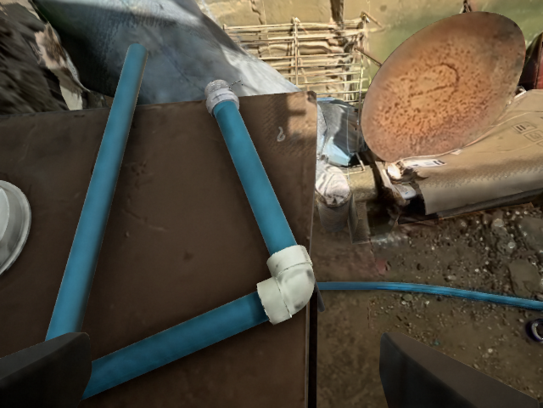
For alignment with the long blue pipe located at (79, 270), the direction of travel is left.
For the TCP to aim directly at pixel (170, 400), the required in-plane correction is six centimetres to the left and thirteen centimetres down.
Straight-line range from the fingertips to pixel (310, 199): twenty-four centimetres.
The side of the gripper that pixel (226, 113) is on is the left.
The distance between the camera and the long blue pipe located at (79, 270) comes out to twenty-nine centimetres.
